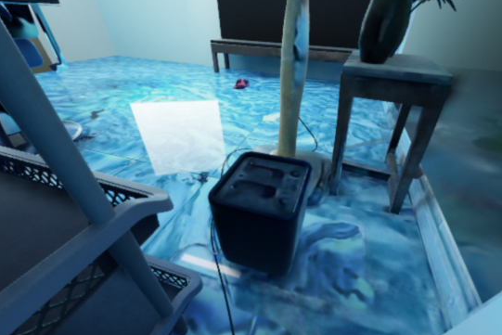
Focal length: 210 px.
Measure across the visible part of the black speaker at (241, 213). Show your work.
Physical size ≈ 31.8 cm
Endpoints: (233, 262), (252, 151)
Size in the image = sqrt((252 - 233)^2 + (262 - 151)^2) = 113 px
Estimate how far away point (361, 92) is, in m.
0.589
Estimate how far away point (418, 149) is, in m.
0.618
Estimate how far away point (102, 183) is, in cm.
35.8
